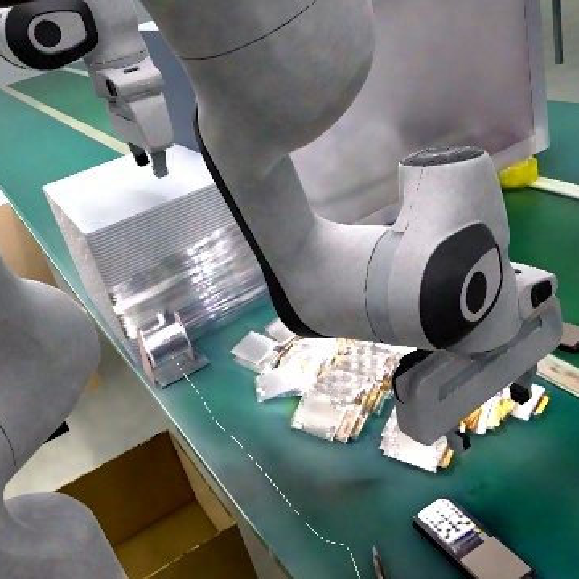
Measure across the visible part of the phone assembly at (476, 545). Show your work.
Actual span ~ 5.2 cm
Opposite edges: (456, 569), (489, 531)
Span in the image = sqrt((489 - 456)**2 + (569 - 531)**2) = 50 px
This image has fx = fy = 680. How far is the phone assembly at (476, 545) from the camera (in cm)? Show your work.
Distance from the camera = focal length * actual span / span in the image = 680 * 5.2 / 50 = 70.7 cm
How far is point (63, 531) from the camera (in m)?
0.47
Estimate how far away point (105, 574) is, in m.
0.50
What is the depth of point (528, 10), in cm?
126.3
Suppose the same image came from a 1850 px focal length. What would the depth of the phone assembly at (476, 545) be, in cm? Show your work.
Distance from the camera = focal length * actual span / span in the image = 1850 * 5.2 / 50 = 192.4 cm
